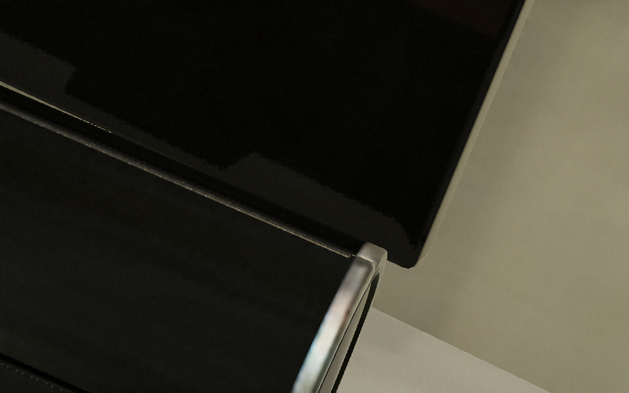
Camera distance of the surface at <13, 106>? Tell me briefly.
52.4 cm from the camera.
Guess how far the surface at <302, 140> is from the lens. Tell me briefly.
The surface at <302, 140> sits about 64.9 cm away.
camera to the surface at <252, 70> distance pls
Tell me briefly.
That's 64.8 cm.
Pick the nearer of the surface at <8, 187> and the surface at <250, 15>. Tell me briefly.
The surface at <8, 187> is in front.
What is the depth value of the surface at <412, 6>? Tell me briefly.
Its depth is about 63.0 cm.
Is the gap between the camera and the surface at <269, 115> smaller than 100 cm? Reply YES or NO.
YES
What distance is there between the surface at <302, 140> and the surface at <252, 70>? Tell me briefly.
The distance is about 2.5 cm.
